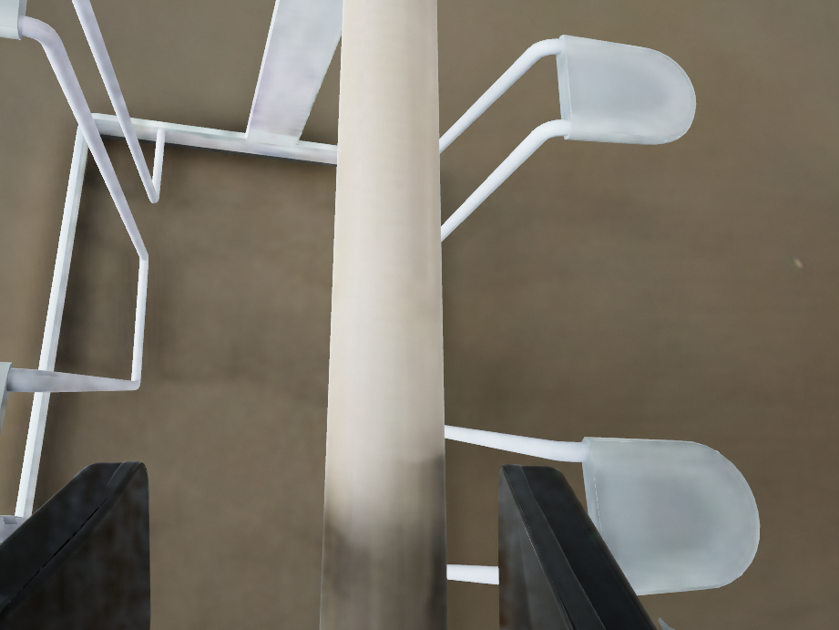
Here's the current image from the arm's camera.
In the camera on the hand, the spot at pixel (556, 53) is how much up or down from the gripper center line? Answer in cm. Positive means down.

-6.5

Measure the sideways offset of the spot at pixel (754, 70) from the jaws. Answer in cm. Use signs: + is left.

-20.3

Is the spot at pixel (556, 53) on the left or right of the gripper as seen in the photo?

right

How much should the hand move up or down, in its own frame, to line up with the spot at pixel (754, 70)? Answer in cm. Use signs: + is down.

-10.8

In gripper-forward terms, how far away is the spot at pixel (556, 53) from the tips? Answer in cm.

4.8

